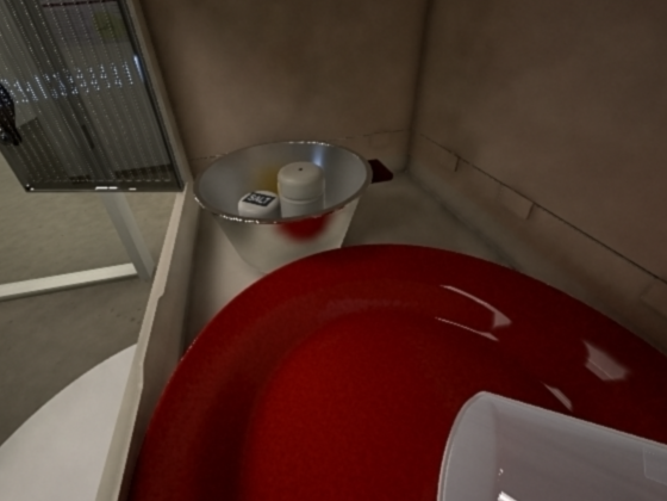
Pixel (194, 437) — depth in meters?
=> 0.152 m
How much farther from the viewer is pixel (381, 136) than pixel (622, 370) in meters?
=> 0.191 m
Looking at this photo, what's the depth of pixel (219, 389) in meters?
=> 0.172 m
Which is the far one, pixel (400, 193) or pixel (223, 443)?
=> Pixel (400, 193)
Estimate the true distance between pixel (194, 437) and pixel (381, 136). Give it in meters.
=> 0.348 m
Find the depth of pixel (159, 494). Give it in meters.
=> 0.130 m
